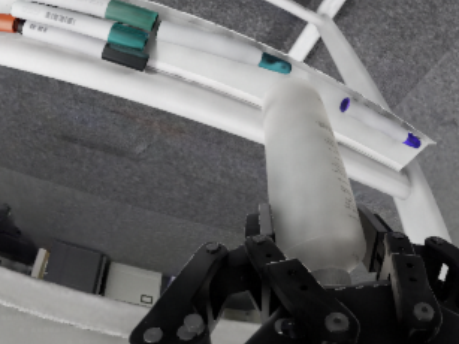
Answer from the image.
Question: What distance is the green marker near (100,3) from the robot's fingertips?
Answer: 228 mm

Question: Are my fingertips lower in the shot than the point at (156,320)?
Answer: no

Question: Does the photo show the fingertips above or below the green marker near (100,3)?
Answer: below

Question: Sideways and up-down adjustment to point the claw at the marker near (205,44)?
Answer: 72 mm left / 104 mm up

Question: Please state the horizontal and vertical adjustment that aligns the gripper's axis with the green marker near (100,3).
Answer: 155 mm left / 146 mm up

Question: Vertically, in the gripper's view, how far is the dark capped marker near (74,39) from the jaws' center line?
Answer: 122 mm up

